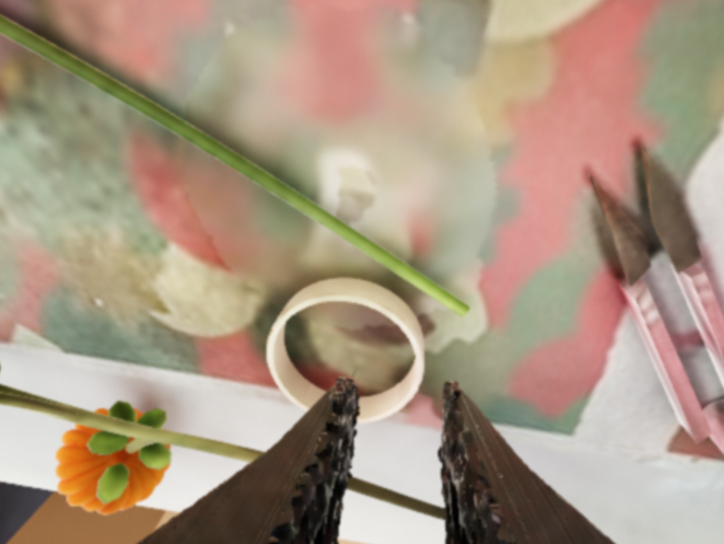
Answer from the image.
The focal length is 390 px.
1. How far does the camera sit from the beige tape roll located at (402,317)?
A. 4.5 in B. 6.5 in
A
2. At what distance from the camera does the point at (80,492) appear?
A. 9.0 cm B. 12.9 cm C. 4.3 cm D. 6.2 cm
B
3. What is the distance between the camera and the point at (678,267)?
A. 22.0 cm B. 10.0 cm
B
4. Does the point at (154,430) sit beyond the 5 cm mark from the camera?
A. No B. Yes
B
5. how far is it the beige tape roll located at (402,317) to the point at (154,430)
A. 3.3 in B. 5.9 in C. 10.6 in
A
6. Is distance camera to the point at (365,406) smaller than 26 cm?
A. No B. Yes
B
